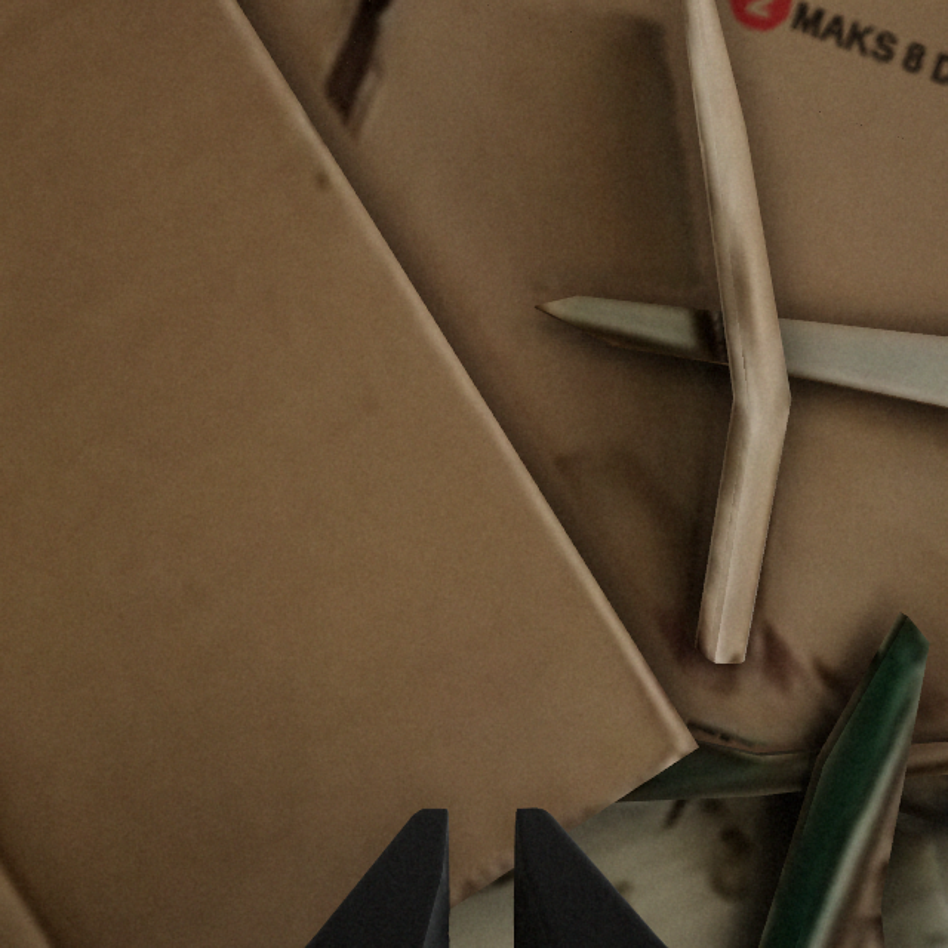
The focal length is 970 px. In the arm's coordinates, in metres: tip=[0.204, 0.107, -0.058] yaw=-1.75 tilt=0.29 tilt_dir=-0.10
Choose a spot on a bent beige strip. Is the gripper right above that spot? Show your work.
Bent beige strip: pixel (729, 174)
Spot straight below the gripper: (485, 767)
Gap right in the image ≈ 0.029 m
Gap up in the image ≈ 0.072 m
Image right, in the arm's axes = (cos(yaw), sin(yaw)) = (cos(-1.75), sin(-1.75)) = (-0.178, -0.984)
Image up, in the arm's axes = (-sin(yaw), cos(yaw)) = (0.984, -0.178)
Move = gap right × image right + gap up × image up = 0.029 × (-0.178, -0.984) + 0.072 × (0.984, -0.178) = (0.066, -0.041) m
Target = tip + move = (0.204, 0.107) + (0.066, -0.041) = (0.270, 0.066) m
Distance to move = √(0.066² + (-0.041)²) = 0.078 m
Lined up (within 0.02 m)? 0.078 ≥ 0.02, so no
